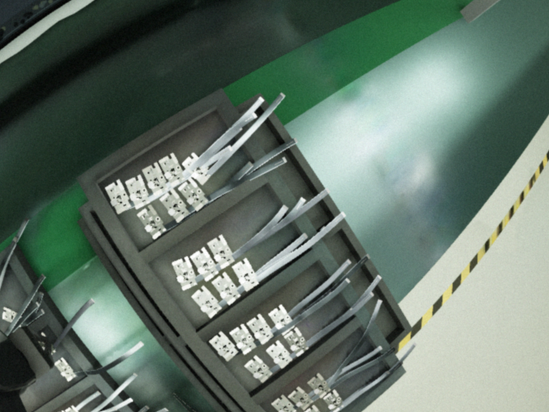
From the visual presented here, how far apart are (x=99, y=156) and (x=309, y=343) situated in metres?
0.423

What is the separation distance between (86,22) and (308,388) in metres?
0.714

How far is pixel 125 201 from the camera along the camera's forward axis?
392mm

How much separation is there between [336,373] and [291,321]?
0.110 meters

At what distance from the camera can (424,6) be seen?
70.8cm

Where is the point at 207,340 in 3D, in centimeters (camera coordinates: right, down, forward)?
(-8.1, 16.3, 39.4)

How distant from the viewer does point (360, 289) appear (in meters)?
0.520

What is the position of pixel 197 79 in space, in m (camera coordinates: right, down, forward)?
(-0.130, -0.214, 0.552)

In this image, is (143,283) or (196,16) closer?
(143,283)

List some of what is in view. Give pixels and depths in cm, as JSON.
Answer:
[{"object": "black rectangular panel", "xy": [33, 14], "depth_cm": 47.4}, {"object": "circuit board", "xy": [140, 192], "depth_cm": 39.6}]

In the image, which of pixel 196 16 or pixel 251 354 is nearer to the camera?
pixel 251 354

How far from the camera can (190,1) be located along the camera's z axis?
58.4 cm

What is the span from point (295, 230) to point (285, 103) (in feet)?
0.828

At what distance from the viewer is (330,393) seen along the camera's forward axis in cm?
44.2

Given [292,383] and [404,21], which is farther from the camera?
[404,21]

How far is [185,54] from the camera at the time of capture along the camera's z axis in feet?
1.809

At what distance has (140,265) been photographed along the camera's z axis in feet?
1.246

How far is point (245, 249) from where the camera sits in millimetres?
428
